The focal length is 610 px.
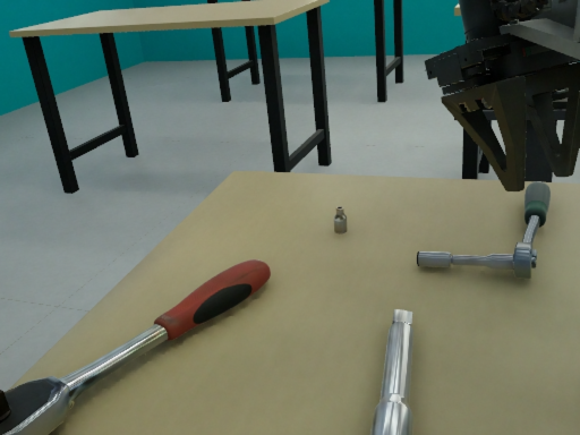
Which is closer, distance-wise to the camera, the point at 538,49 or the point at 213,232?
the point at 538,49

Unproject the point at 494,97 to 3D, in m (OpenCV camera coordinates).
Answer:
(0.125, -0.073, 0.372)

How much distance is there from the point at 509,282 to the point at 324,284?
0.136 m

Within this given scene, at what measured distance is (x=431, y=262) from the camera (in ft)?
1.535

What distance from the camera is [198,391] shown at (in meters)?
0.370

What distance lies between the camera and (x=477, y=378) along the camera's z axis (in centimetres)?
35.6

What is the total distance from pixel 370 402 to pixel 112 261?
1941 millimetres

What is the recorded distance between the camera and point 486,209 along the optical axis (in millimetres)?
560

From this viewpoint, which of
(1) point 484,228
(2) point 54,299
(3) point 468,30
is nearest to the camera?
(3) point 468,30

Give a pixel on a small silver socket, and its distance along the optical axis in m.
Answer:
[339, 228], 0.540 m

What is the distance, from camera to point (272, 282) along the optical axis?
478mm

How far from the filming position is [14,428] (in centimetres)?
32.4

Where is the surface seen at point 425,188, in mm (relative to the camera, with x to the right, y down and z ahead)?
(137, -29, 617)

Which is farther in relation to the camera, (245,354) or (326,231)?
(326,231)

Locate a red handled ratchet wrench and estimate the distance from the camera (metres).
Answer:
(42, 415), 0.336 metres

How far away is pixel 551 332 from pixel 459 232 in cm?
14.9

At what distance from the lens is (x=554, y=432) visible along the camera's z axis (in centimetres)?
31.4

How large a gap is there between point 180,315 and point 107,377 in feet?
0.201

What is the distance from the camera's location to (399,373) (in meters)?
0.341
